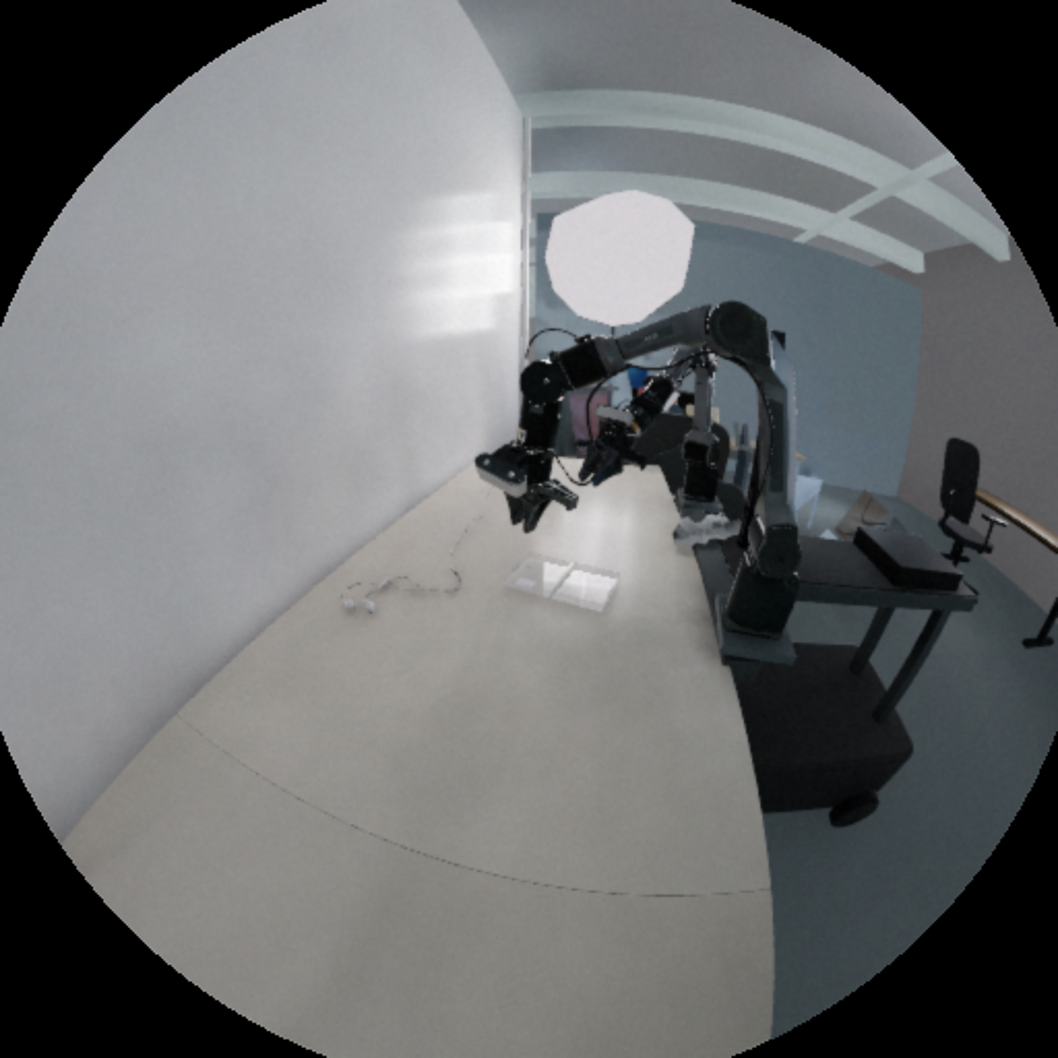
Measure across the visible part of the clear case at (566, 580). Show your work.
True span: about 18.8 cm
Opposite edges: (512, 567), (611, 592)
Span in the image = sqrt((611 - 512)^2 + (592 - 567)^2) = 102 px
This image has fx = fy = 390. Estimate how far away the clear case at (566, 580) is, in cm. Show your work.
Distance from the camera = focal length * true span / span in the image = 390 * 18.8 / 102 = 71.9 cm
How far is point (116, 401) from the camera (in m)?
0.239
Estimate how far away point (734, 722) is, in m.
0.383
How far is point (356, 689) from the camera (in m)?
0.434
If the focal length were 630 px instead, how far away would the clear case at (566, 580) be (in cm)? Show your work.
Distance from the camera = focal length * true span / span in the image = 630 * 18.8 / 102 = 116.1 cm
